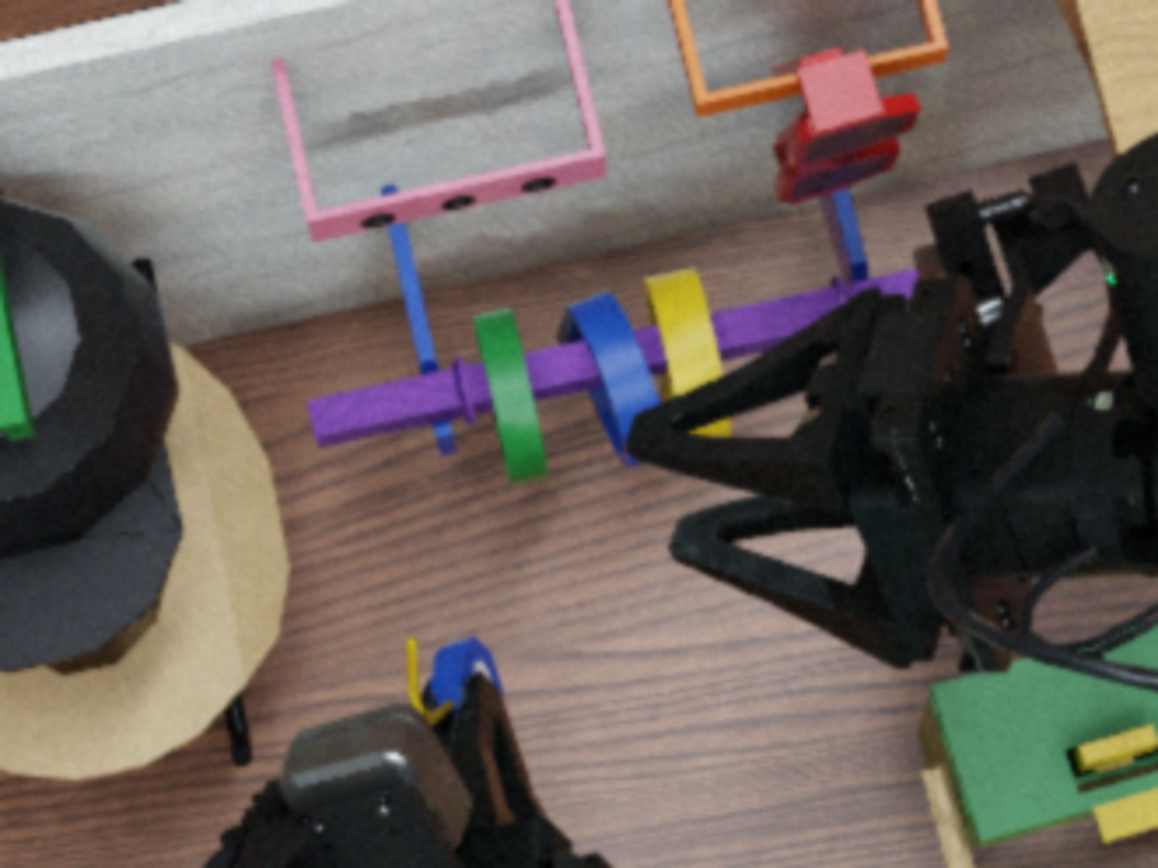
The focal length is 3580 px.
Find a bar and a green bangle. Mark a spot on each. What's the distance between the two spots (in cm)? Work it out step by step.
Bar: pixel (404, 400), depth ≈ 124.4 cm
Green bangle: pixel (516, 372), depth ≈ 124.0 cm
Gap in the image plane ≈ 4.0 cm
Depth gap = 124.4 − 124.0 = 0.4 cm
Total distance = √(gap in the image plane² + depth gap²) = √(4.0² + 0.4²) = 4.0 cm
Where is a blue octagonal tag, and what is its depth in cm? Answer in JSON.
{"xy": [453, 673], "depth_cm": 107.9}
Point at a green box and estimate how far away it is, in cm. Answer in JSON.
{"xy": [1121, 768], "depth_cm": 125.5}
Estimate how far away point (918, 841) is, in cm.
132.3
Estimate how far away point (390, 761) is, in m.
0.97
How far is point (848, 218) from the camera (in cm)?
125.1
